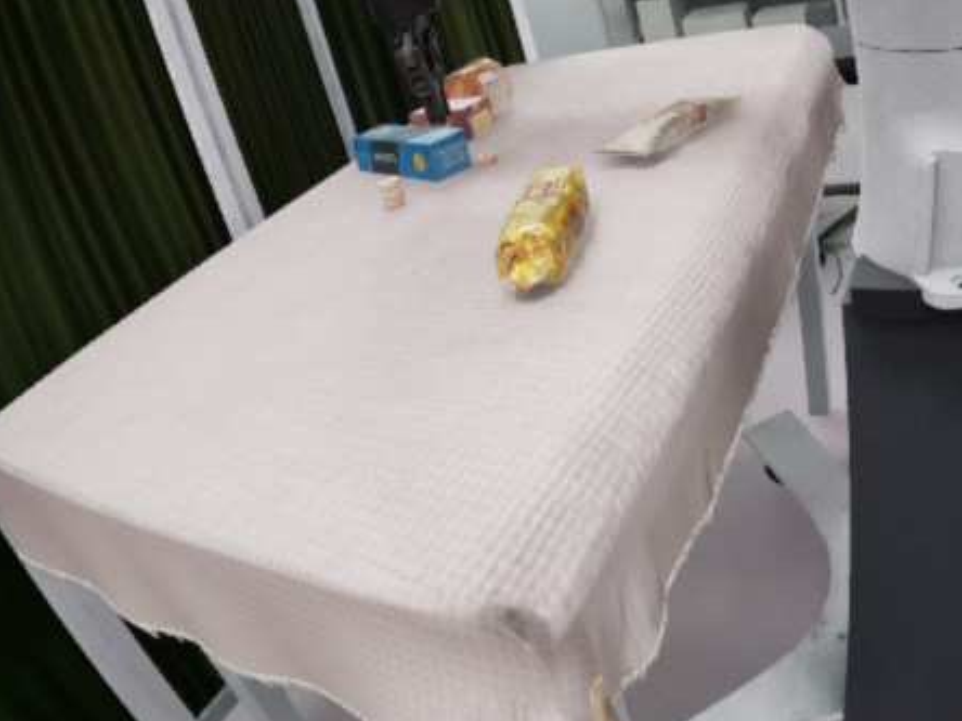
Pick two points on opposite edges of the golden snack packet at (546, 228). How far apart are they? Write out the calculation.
Physical size: about 5.8 cm
Endpoints: (511, 211), (577, 244)
Apparent size = sqrt((577 - 511)^2 + (244 - 211)^2) = 74 px
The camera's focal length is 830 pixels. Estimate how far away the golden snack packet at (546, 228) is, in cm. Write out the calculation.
Depth = focal length * physical size / apparent size = 830 * 5.8 / 74 = 65.1 cm
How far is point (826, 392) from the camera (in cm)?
143.7
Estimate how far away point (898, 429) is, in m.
0.505
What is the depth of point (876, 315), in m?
0.461
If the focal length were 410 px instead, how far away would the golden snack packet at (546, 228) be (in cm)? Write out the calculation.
Depth = focal length * physical size / apparent size = 410 * 5.8 / 74 = 32.1 cm
